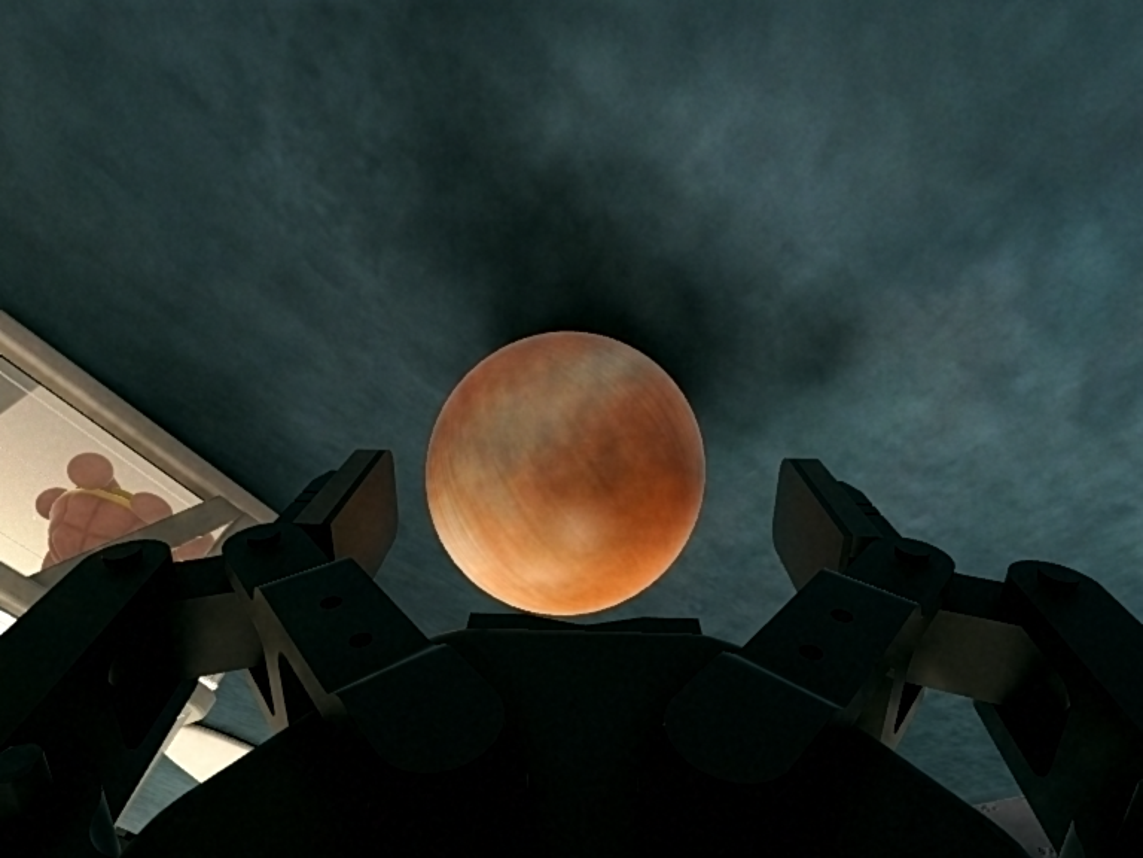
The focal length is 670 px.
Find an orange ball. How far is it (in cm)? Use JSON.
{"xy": [587, 471], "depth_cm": 12.0}
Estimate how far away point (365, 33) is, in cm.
13.1
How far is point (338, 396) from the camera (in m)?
0.202
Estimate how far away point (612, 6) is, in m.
0.118
